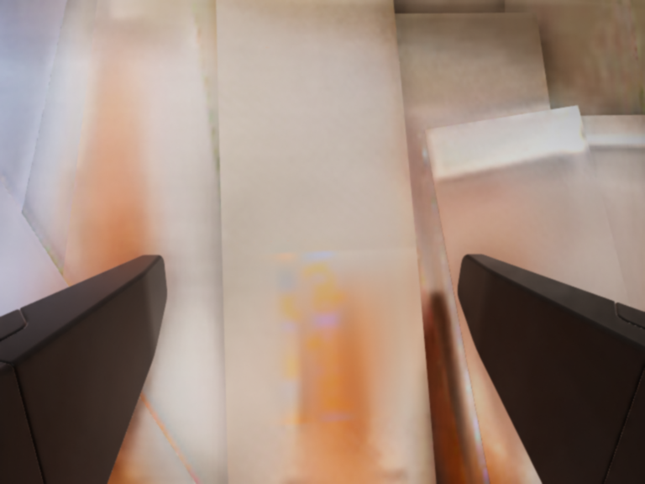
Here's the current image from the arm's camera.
Does point <149, 80> fall at a range of less than 20 cm from the camera? Return a boolean. Answer: true
Which is nearer to the camera, would you say: point <22, 335> or point <327, 263>? Answer: point <22, 335>
For point <161, 404> and point <595, 442>, whose distance to the camera is larger? Answer: point <161, 404>
What is the true 3D distance from point <346, 389> to point <327, 263> in centimetres? Answer: 2.9
is point <346, 389> further away than 6.8 cm from cam
Return a boolean. Answer: true
distance camera point <153, 302>
Answer in centimetres. Answer: 9.6
Compute the norm of the vector from point <161, 404> to point <22, 335>. Answer in centimetres. Answer: 5.7
How far does point <153, 302> sit from point <149, 80> in centimetres? Answer: 6.0
